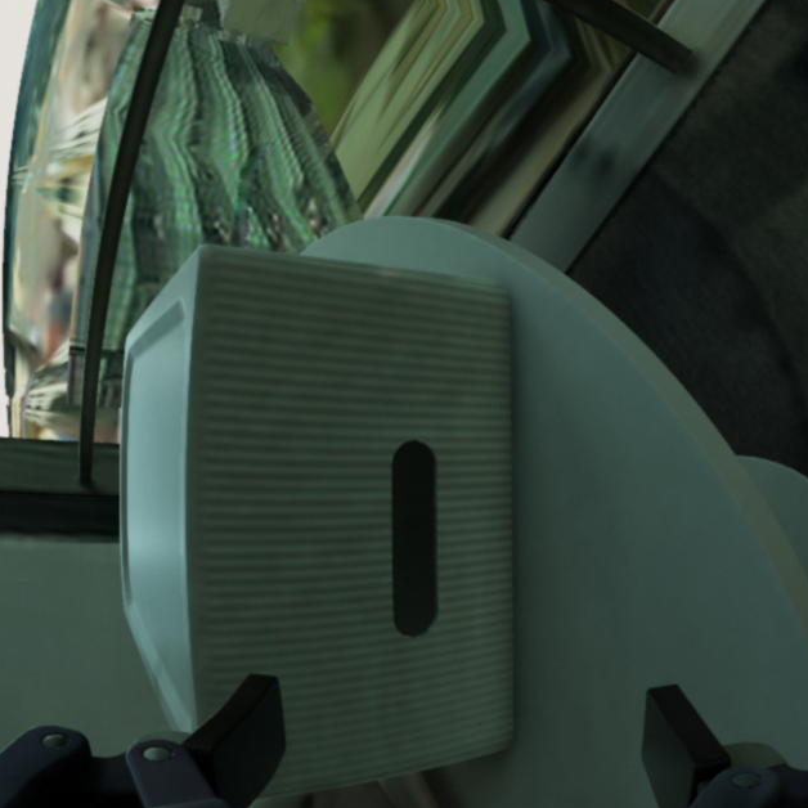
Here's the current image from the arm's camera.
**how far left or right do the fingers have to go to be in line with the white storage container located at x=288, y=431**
8.2 cm left

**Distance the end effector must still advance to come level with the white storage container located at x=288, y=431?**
12.1 cm

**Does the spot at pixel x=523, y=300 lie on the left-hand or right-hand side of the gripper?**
right

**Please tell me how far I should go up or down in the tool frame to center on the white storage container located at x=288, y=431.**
6.2 cm up

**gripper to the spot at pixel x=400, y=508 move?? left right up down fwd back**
5.5 cm left / 0.3 cm up / 28.3 cm forward

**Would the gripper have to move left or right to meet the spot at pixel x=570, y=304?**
right

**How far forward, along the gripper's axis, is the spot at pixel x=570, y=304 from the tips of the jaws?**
15.9 cm

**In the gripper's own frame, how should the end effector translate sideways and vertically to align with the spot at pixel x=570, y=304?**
4.6 cm right / 12.4 cm up

